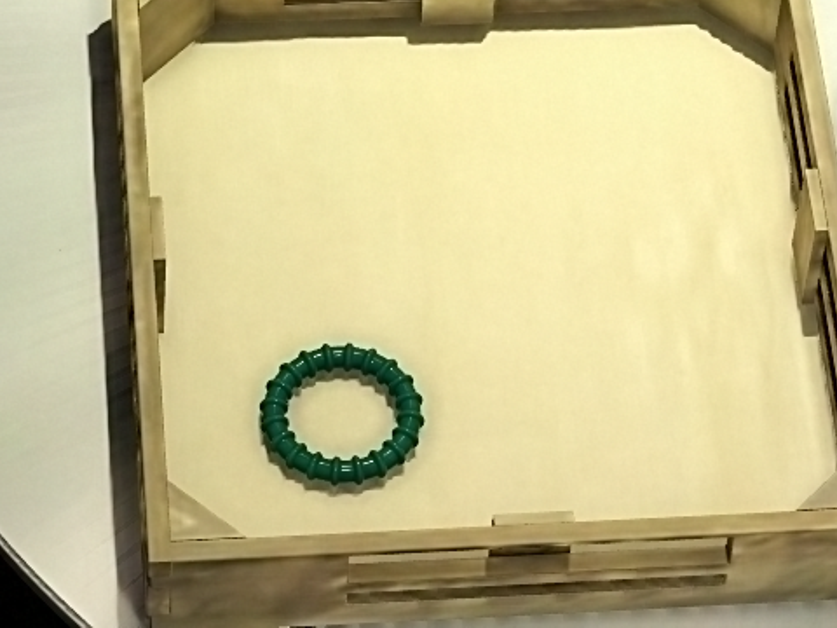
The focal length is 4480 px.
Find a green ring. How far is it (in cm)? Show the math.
Location: (274, 410)
Opposite edges: (263, 419), (420, 408)
Apparent size = sqrt((420 - 263)^2 + (419 - 408)^2) = 157 px
Physical size: about 6.1 cm
Distance = focal length * physical size / apparent size = 4480 * 6.1 / 157 = 174.1 cm
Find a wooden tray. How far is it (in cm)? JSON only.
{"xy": [579, 210], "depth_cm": 181.8}
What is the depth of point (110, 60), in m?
1.852
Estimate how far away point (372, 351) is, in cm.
175.6
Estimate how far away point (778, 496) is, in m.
1.741
